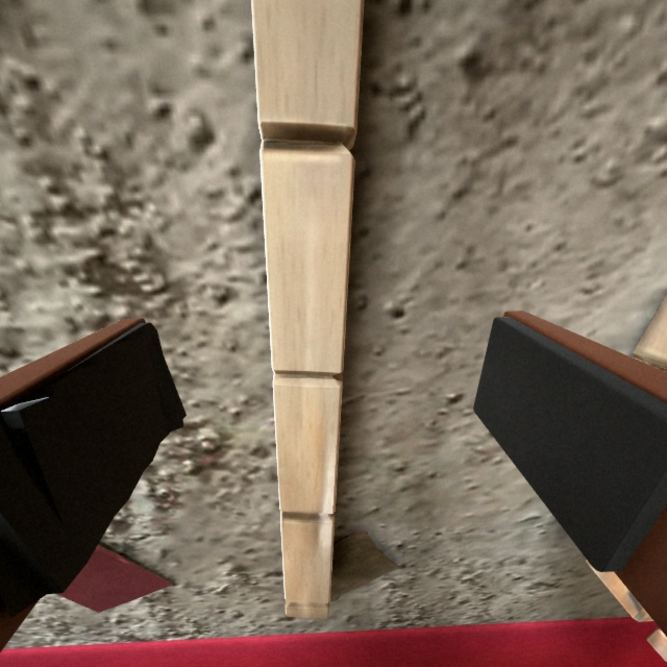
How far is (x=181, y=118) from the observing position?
0.300 feet

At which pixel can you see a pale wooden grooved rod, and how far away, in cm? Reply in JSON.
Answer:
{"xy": [312, 132], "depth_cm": 7.2}

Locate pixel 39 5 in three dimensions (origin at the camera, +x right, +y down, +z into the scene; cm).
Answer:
(-8.3, -9.3, 8.0)

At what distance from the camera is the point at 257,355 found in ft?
0.415

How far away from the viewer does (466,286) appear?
0.118 m

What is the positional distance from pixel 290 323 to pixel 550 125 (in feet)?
0.368

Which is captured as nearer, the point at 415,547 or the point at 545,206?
the point at 545,206

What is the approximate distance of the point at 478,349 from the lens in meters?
0.131

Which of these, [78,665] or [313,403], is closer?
[313,403]

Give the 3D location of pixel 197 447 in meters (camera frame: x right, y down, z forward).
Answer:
(-0.071, 0.059, 0.146)

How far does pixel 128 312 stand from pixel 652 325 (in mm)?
228

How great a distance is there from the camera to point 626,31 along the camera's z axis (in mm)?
88

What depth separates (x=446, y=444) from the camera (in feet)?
0.502

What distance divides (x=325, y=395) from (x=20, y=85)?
13.6 centimetres

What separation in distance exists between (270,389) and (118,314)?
70 millimetres

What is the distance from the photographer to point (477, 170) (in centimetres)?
10.1

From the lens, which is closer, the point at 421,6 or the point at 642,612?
the point at 421,6

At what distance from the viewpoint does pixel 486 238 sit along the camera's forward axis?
0.111 meters
